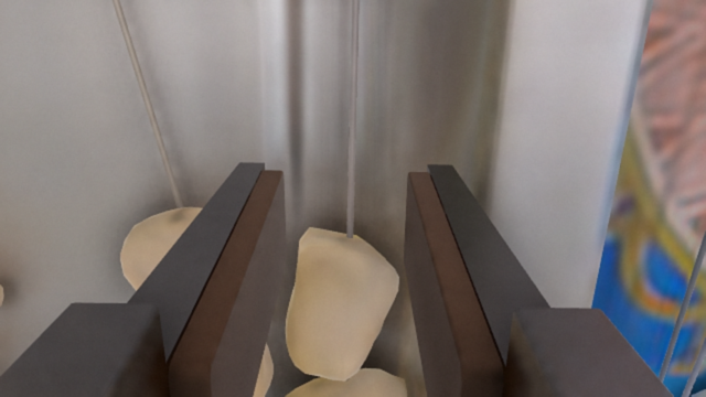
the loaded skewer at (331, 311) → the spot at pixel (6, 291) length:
0.091m.
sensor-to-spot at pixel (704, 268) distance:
0.157m.
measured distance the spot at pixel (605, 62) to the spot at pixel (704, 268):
0.101m.
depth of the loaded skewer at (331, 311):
0.137m.
